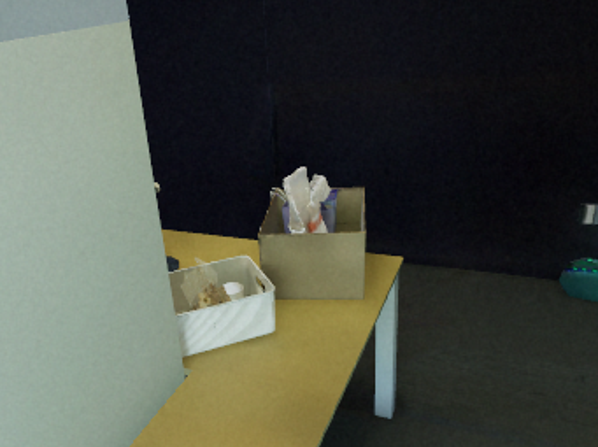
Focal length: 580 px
Query: What's the camera-distance offset of the point at column 277, row 191 beyond the white bag located at column 307, row 205?
Result: ~0.3 m.
Query: Tell me the distance from the viewpoint to the point at column 302, row 281.
Result: ~2.0 m.
Query: Where along the depth axis is the point at column 307, row 239, counting from the camera?
Result: ~2.0 m.
Query: Range to the point at column 239, row 270?
Result: ~2.1 m.
Query: Report the point-to-point distance between the point at column 239, row 270 and the white bag located at column 307, row 205.
Result: ~0.3 m.
Query: How far apart, point to point, are the point at column 360, row 255 and the point at column 277, row 191?
Result: ~0.6 m.
Query: Find the distance between the point at column 360, row 255 and the camera.
Result: ~2.0 m.
Query: Along the viewing direction, how far away is the point at column 290, row 256?
Result: ~2.0 m.
